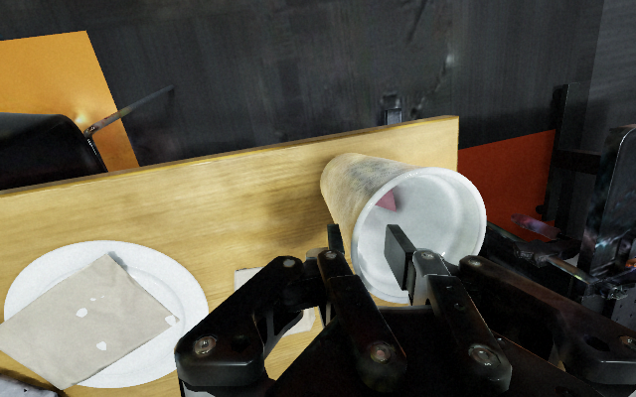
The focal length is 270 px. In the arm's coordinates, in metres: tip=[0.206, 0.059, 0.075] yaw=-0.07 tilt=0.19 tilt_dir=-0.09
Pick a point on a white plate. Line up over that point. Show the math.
White plate: pixel (154, 273)
Spot straight below the gripper: (356, 231)
Offset right in the image ≈ -0.173 m
Offset up in the image ≈ -0.088 m
Image right, in the arm's axes = (cos(yaw), sin(yaw)) = (cos(-0.07), sin(-0.07)) = (0.998, -0.070)
Image up, in the arm's axes = (-sin(yaw), cos(yaw)) = (0.070, 0.998)
Move = offset right × image right + offset up × image up = -0.173 × (0.998, -0.070) + (-0.088) × (0.070, 0.998) = (-0.179, -0.076) m
New position = tip + move = (0.206, 0.059) + (-0.179, -0.076) = (0.027, -0.017) m
Length of the move = √((-0.179)² + (-0.076)²) = 0.194 m
Lined up already (within 0.02 m)? 0.194 ≥ 0.02, so no
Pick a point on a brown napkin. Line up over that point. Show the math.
Brown napkin: pixel (55, 333)
Spot straight below the gripper: (356, 231)
Offset right in the image ≈ -0.270 m
Offset up in the image ≈ -0.141 m
Image right, in the arm's axes = (cos(yaw), sin(yaw)) = (cos(-0.07), sin(-0.07)) = (0.998, -0.070)
Image up, in the arm's axes = (-sin(yaw), cos(yaw)) = (0.070, 0.998)
Move = offset right × image right + offset up × image up = -0.270 × (0.998, -0.070) + (-0.141) × (0.070, 0.998) = (-0.279, -0.122) m
New position = tip + move = (0.206, 0.059) + (-0.279, -0.122) = (-0.073, -0.063) m
Length of the move = √((-0.279)² + (-0.122)²) = 0.305 m
Lined up already (within 0.02 m)? 0.305 ≥ 0.02, so no
